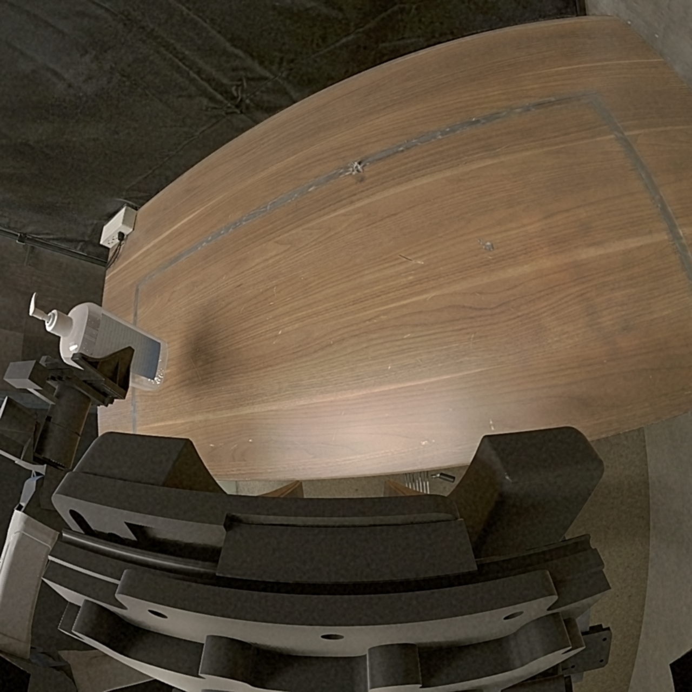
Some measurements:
Q: Depth estimate for point (304, 349), please.
A: Roughly 51.2 centimetres
Q: From this vantage point, how far off is the white power outlet box seen at (123, 222)?
A: Roughly 80.9 centimetres
Q: Point (139, 608) vs point (317, 405): is the first one farther from the camera?
A: Nope
Q: Given point (311, 99) and point (566, 311), return the one closer to the camera.
A: Point (566, 311)
